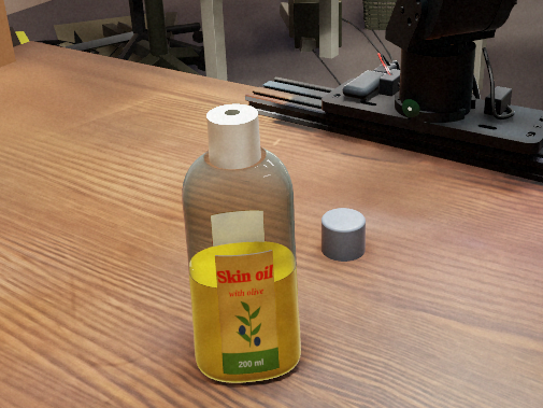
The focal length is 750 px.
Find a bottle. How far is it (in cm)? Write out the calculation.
Pixel: (224, 284)
Edge pixels: (231, 104), (250, 382)
Size in pixels = √((250 − 231)² + (382 − 104)²) = 279 px
Real size ≈ 15.9 cm
Distance = focal length × real size / size in pixels = 750 × 15.9 / 279 = 42.7 cm
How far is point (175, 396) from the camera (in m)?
0.431
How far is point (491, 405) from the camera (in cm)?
41.0
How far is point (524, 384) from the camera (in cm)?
42.2
